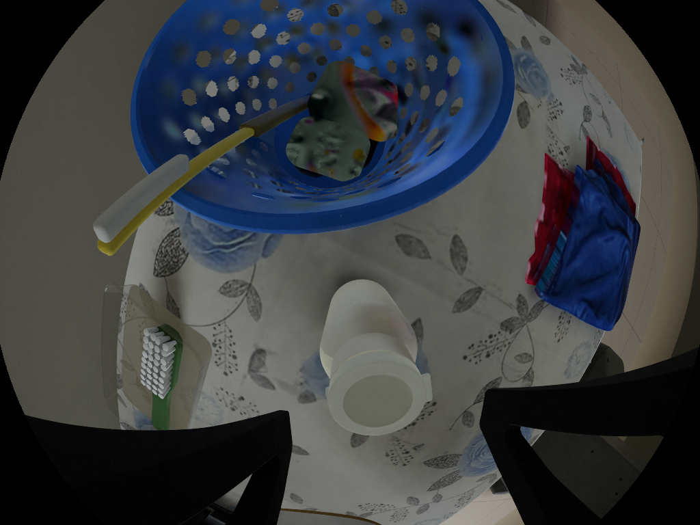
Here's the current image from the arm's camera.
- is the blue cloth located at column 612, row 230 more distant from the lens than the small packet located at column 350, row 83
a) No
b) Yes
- b
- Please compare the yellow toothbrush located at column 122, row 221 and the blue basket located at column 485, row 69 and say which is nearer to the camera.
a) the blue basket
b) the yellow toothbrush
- b
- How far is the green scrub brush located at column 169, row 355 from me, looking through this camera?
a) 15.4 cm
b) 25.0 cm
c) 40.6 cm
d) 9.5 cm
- a
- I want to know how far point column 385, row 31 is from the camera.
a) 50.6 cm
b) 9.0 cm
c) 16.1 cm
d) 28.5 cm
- b
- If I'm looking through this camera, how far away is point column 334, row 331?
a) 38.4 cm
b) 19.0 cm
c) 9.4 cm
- c
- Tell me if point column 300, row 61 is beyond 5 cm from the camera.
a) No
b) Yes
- b
